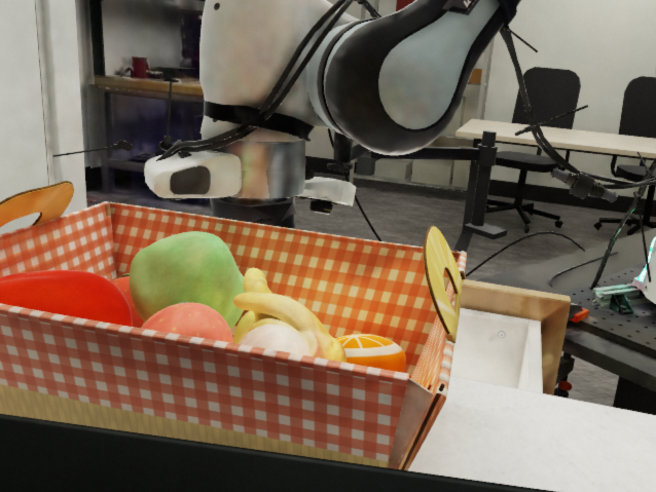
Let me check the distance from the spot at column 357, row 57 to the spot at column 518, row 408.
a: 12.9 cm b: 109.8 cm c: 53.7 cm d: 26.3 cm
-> d
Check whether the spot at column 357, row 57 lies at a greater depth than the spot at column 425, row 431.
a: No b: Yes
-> b
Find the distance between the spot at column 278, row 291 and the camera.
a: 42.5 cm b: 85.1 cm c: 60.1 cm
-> a
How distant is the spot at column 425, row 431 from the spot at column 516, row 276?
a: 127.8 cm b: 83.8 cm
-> b
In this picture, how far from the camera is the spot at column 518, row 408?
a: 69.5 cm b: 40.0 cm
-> b
